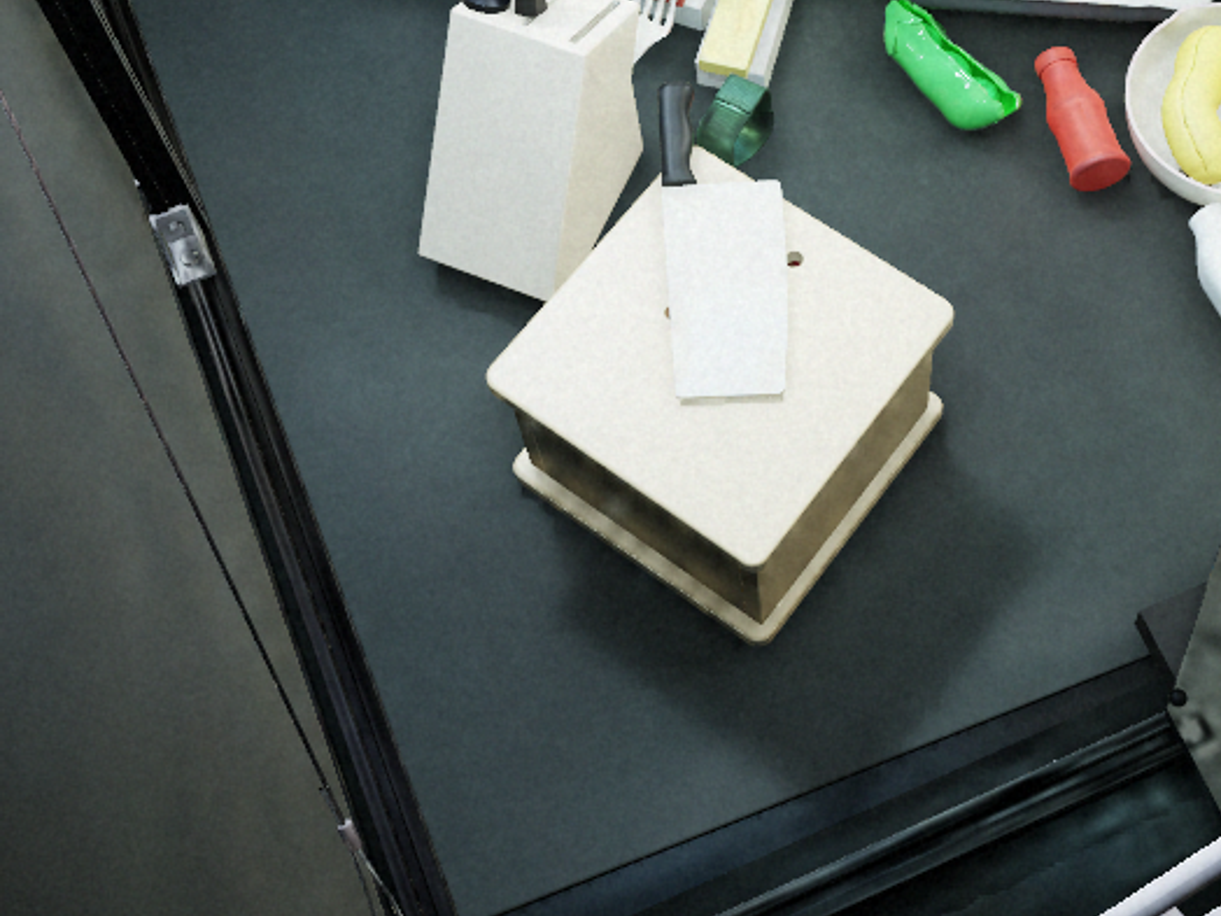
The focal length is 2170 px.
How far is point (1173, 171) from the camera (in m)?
1.069
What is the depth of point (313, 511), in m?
1.031
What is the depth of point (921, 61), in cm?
111.8
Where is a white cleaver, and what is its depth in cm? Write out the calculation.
Position in the image: (735, 318)
Endpoints: (664, 242), (785, 235)
Apparent size = sqrt((785 - 664)^2 + (242 - 235)^2) = 121 px
Physical size ≈ 5.4 cm
Depth = focal length * physical size / apparent size = 2170 * 5.4 / 121 = 96.8 cm
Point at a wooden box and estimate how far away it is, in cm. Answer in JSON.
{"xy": [737, 497], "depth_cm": 91.2}
